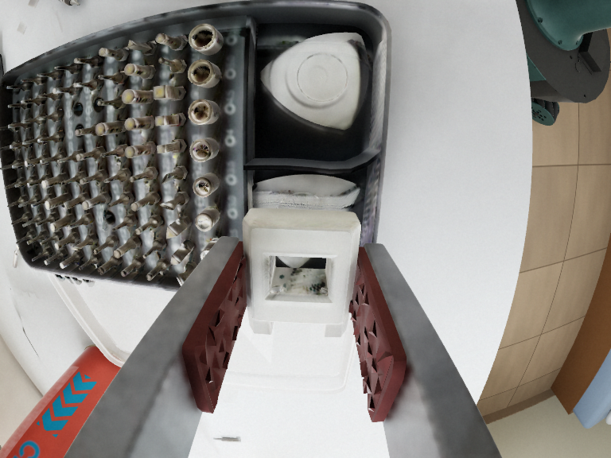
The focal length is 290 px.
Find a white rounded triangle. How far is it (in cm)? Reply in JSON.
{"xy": [321, 68], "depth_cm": 8.1}
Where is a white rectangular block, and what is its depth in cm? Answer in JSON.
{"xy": [286, 292], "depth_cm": 6.9}
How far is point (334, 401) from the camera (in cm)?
18.3
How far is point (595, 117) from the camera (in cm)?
73.5
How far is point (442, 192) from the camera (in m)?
0.13
